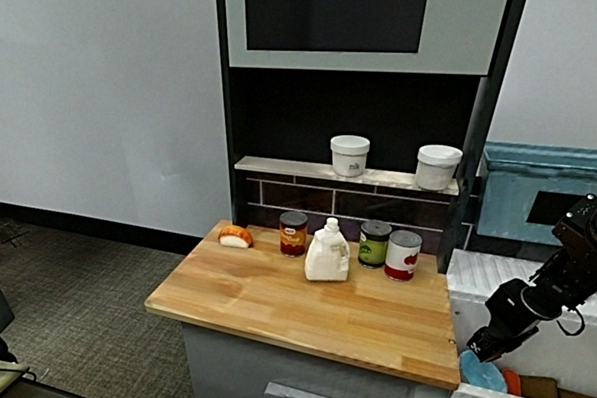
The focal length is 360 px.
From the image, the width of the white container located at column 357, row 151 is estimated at 47 millimeters.
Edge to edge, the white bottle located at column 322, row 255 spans 60 millimeters.
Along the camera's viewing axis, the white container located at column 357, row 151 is 501 millimeters out.
